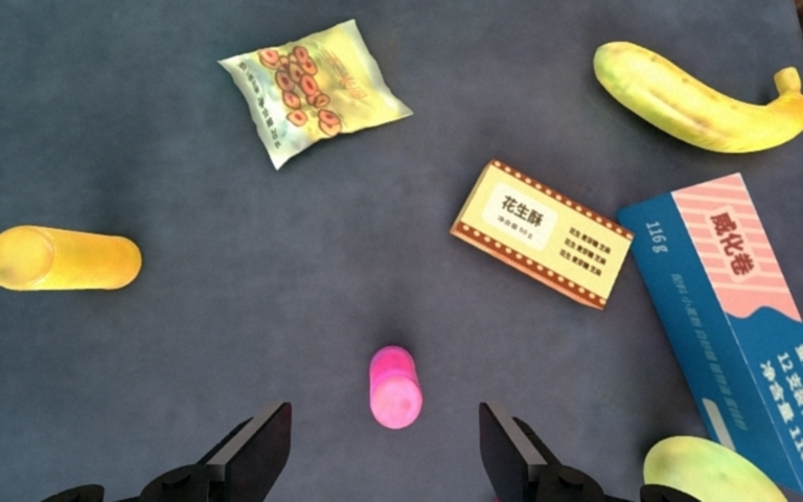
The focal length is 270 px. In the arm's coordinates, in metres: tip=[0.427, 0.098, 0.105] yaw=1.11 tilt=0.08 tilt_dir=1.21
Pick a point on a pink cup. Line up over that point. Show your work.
Pink cup: pixel (392, 404)
Spot straight below the gripper: (383, 383)
Gap right in the picture ≈ 0.005 m
Gap up in the picture ≈ -0.011 m
Picture right, in the arm's axes = (cos(yaw), sin(yaw)) = (cos(1.11), sin(1.11)) = (0.445, 0.896)
Picture up, in the arm's axes = (-sin(yaw), cos(yaw)) = (-0.896, 0.445)
Move = gap right · picture right + gap up · picture up = 0.005 · (0.445, 0.896) + (-0.011) · (-0.896, 0.445) = (0.012, 0.000) m
Goal = tip + move = (0.427, 0.098) + (0.012, 0.000) = (0.439, 0.098) m
Distance to move = √(0.012² + 0.000²) = 0.012 m
Already lined up (within 0.02 m)? 0.012 < 0.02, so yes
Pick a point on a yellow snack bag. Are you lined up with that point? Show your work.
Yellow snack bag: pixel (288, 110)
Spot straight below the gripper: (383, 383)
Gap right in the picture ≈ -0.068 m
Gap up in the picture ≈ 0.178 m
Picture right, in the arm's axes = (cos(yaw), sin(yaw)) = (cos(1.11), sin(1.11)) = (0.445, 0.896)
Picture up, in the arm's axes = (-sin(yaw), cos(yaw)) = (-0.896, 0.445)
Move = gap right · picture right + gap up · picture up = -0.068 · (0.445, 0.896) + 0.178 · (-0.896, 0.445) = (-0.190, 0.018) m
Goal = tip + move = (0.427, 0.098) + (-0.190, 0.018) = (0.237, 0.116) m
Distance to move = √((-0.190)² + 0.018²) = 0.191 m
Lined up (within 0.02 m)? 0.191 ≥ 0.02, so no
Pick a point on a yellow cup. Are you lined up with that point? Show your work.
Yellow cup: pixel (72, 255)
Spot straight below the gripper: (383, 383)
Gap right in the picture ≈ -0.172 m
Gap up in the picture ≈ 0.070 m
Picture right, in the arm's axes = (cos(yaw), sin(yaw)) = (cos(1.11), sin(1.11)) = (0.445, 0.896)
Picture up, in the arm's axes = (-sin(yaw), cos(yaw)) = (-0.896, 0.445)
Move = gap right · picture right + gap up · picture up = -0.172 · (0.445, 0.896) + 0.070 · (-0.896, 0.445) = (-0.139, -0.123) m
Goal = tip + move = (0.427, 0.098) + (-0.139, -0.123) = (0.288, -0.025) m
Distance to move = √((-0.139)² + (-0.123)²) = 0.186 m
Lined up (within 0.02 m)? 0.186 ≥ 0.02, so no
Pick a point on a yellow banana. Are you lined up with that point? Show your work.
Yellow banana: pixel (648, 78)
Spot straight below the gripper: (383, 383)
Gap right in the picture ≈ 0.202 m
Gap up in the picture ≈ 0.206 m
Picture right, in the arm's axes = (cos(yaw), sin(yaw)) = (cos(1.11), sin(1.11)) = (0.445, 0.896)
Picture up, in the arm's axes = (-sin(yaw), cos(yaw)) = (-0.896, 0.445)
Move = gap right · picture right + gap up · picture up = 0.202 · (0.445, 0.896) + 0.206 · (-0.896, 0.445) = (-0.095, 0.273) m
Goal = tip + move = (0.427, 0.098) + (-0.095, 0.273) = (0.332, 0.371) m
Distance to move = √((-0.095)² + 0.273²) = 0.289 m
Lined up (within 0.02 m)? 0.289 ≥ 0.02, so no
